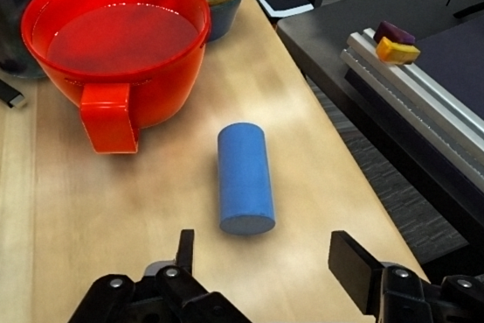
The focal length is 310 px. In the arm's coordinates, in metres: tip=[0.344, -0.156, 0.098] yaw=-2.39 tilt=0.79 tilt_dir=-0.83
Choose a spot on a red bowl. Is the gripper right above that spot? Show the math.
Red bowl: pixel (157, 43)
Spot straight below the gripper: (245, 268)
Gap right in the image ~ -0.070 m
Gap up in the image ~ 0.176 m
Image right, in the arm's axes = (cos(yaw), sin(yaw)) = (cos(-2.39), sin(-2.39)) = (-0.731, -0.683)
Image up, in the arm's axes = (-sin(yaw), cos(yaw)) = (0.683, -0.731)
Move = gap right * image right + gap up * image up = -0.070 * (-0.731, -0.683) + 0.176 * (0.683, -0.731) = (0.171, -0.081) m
New position = tip + move = (0.344, -0.156) + (0.171, -0.081) = (0.515, -0.237) m
Length of the move = sqrt(0.171**2 + (-0.081)**2) = 0.189 m
Lined up (within 0.02 m)? 0.189 >= 0.02, so no
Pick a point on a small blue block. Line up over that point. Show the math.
Small blue block: pixel (243, 159)
Spot straight below the gripper: (245, 268)
Gap right in the image ~ -0.001 m
Gap up in the image ~ 0.064 m
Image right, in the arm's axes = (cos(yaw), sin(yaw)) = (cos(-2.39), sin(-2.39)) = (-0.731, -0.683)
Image up, in the arm's axes = (-sin(yaw), cos(yaw)) = (0.683, -0.731)
Move = gap right * image right + gap up * image up = -0.001 * (-0.731, -0.683) + 0.064 * (0.683, -0.731) = (0.044, -0.046) m
New position = tip + move = (0.344, -0.156) + (0.044, -0.046) = (0.388, -0.202) m
Length of the move = sqrt(0.044**2 + (-0.046)**2) = 0.064 m
Already lined up (within 0.02 m)? 0.064 >= 0.02, so no
